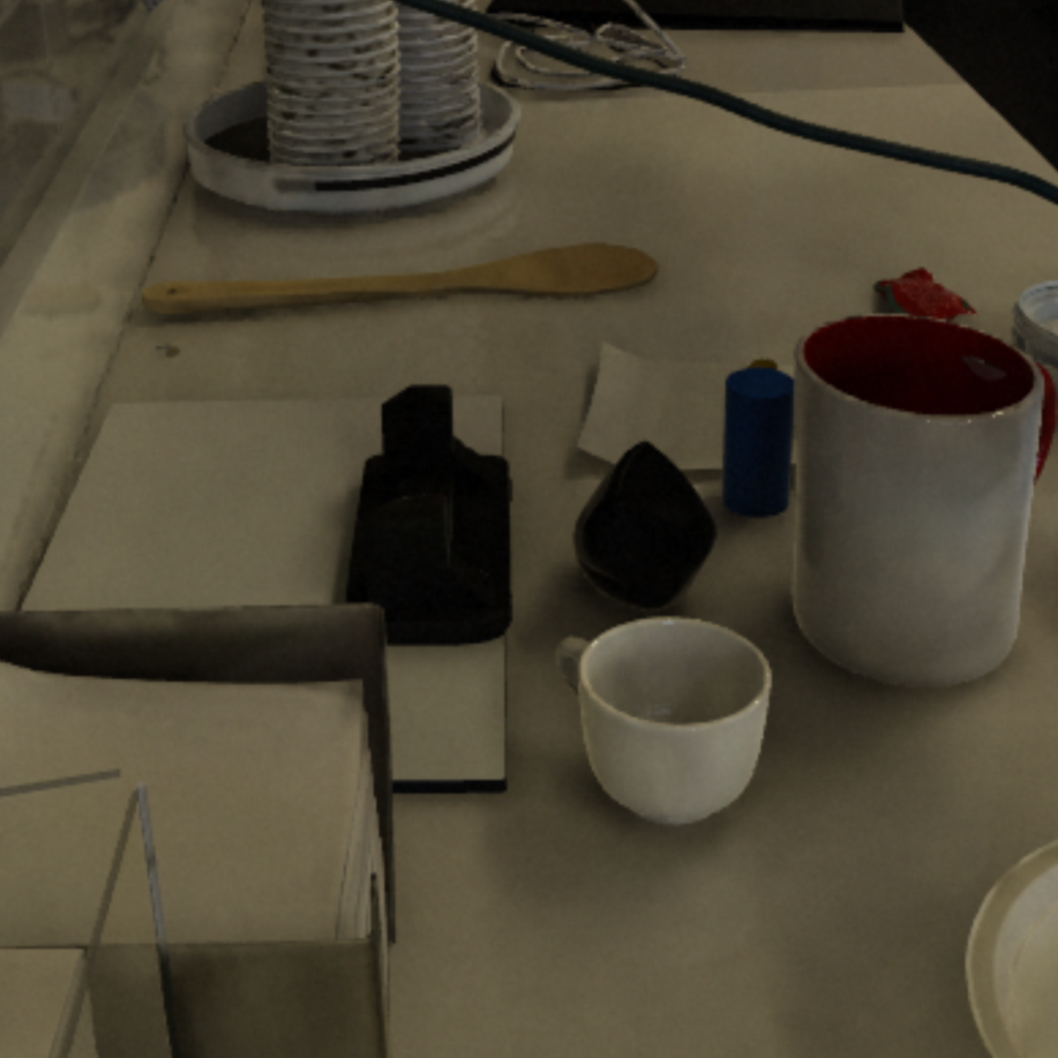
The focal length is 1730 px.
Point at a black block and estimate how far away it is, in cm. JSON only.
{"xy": [443, 560], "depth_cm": 67.0}
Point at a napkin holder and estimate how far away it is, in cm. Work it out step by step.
Position in the image: (260, 1023)
Opposite edges: (180, 1036), (389, 1008)
Size in pixels = √((389 − 180)² + (1036 − 1008)²) = 211 px
Actual size ≈ 4.8 cm
Depth = focal length × actual size / size in pixels = 1730 × 4.8 / 211 = 39.4 cm
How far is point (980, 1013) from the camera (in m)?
0.431
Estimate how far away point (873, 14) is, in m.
1.491
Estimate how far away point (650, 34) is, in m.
1.514
